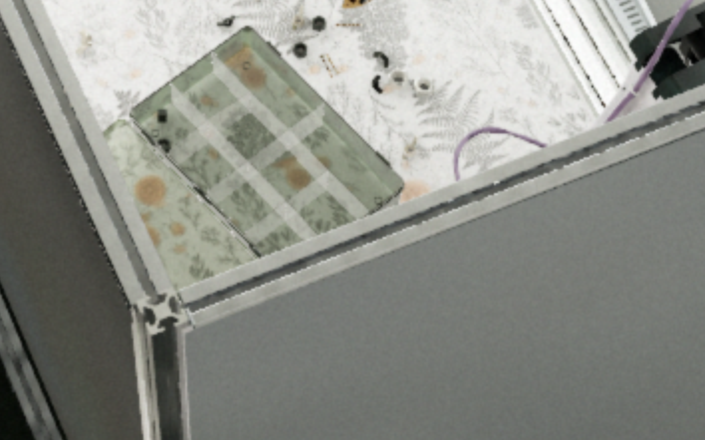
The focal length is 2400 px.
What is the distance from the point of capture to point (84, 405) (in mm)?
2453

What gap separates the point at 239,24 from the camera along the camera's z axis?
3035 millimetres

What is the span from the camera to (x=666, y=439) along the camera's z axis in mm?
2619

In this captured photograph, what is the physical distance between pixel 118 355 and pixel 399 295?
0.246 metres

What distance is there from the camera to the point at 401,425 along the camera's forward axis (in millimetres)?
2204

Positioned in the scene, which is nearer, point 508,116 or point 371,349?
point 371,349

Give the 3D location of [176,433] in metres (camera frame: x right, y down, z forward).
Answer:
(-0.149, 0.180, 2.030)

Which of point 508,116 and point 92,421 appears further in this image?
point 508,116

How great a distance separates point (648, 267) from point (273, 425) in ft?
1.179

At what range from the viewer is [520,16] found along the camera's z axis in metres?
3.057

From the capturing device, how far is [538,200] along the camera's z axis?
6.174 ft

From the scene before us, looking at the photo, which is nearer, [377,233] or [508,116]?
[377,233]

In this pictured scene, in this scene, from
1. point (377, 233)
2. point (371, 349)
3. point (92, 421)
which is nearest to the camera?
point (377, 233)

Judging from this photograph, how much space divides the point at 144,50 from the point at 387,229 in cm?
120.1

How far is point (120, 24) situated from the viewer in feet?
9.937

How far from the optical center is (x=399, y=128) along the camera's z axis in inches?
117.24

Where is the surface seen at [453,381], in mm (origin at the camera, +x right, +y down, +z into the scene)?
(90, 145, 2161)

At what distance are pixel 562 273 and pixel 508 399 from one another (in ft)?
0.854

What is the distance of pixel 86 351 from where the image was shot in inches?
87.87

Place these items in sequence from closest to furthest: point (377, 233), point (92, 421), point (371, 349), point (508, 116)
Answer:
point (377, 233) → point (371, 349) → point (92, 421) → point (508, 116)

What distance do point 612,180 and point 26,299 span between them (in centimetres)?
93.5

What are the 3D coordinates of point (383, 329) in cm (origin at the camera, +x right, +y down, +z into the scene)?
(2.5, 9.0, 197.8)

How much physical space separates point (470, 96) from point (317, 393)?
1.023 metres
